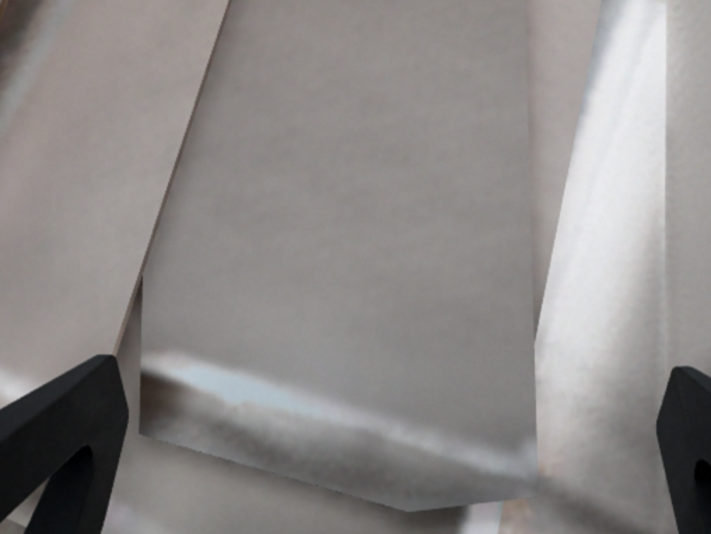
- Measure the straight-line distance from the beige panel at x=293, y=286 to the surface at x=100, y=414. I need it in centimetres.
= 5.4
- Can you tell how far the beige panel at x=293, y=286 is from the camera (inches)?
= 6.1
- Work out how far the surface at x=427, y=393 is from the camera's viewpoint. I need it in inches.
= 5.8
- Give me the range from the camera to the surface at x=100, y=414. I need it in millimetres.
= 111
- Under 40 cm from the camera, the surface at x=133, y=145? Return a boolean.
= true
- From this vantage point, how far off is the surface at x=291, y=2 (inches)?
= 7.1
